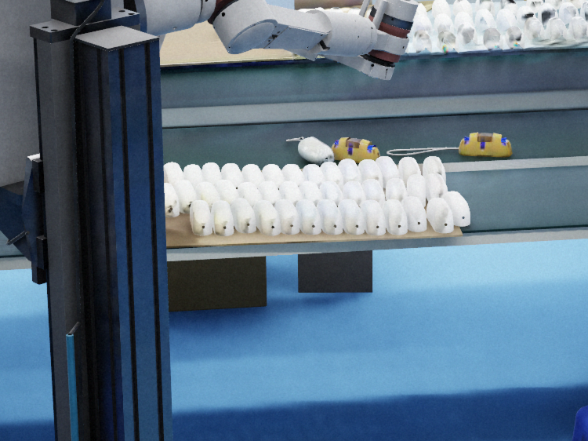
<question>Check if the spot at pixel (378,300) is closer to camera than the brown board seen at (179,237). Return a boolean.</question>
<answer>false</answer>
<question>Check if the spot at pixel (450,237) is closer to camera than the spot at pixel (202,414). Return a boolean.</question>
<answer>true</answer>
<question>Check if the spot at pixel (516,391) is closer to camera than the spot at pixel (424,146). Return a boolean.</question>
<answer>false</answer>
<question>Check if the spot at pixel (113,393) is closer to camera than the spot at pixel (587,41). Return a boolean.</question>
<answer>true</answer>
